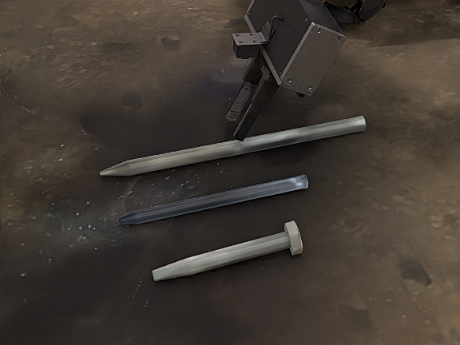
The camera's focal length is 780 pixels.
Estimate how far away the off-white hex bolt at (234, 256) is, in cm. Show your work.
Actual size ≈ 13.6 cm
Opposite edges: (174, 277), (300, 235)
Size in pixels = sqrt((300 - 174)^2 + (277 - 235)^2) = 133 px
Distance = focal length * actual size / size in pixels = 780 * 13.6 / 133 = 79.8 cm
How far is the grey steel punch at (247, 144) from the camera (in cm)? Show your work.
Actual size ≈ 32.9 cm
Opposite edges: (99, 173), (365, 122)
Size in pixels = sqrt((365 - 99)^2 + (173 - 122)^2) = 271 px
Distance = focal length * actual size / size in pixels = 780 * 32.9 / 271 = 94.7 cm
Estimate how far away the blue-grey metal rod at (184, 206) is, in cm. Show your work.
Actual size ≈ 21.6 cm
Opposite edges: (118, 221), (307, 180)
Size in pixels = sqrt((307 - 118)^2 + (221 - 180)^2) = 193 px
Distance = focal length * actual size / size in pixels = 780 * 21.6 / 193 = 87.3 cm
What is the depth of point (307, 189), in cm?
90.2
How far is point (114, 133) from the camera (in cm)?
100.1
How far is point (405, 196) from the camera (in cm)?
88.6
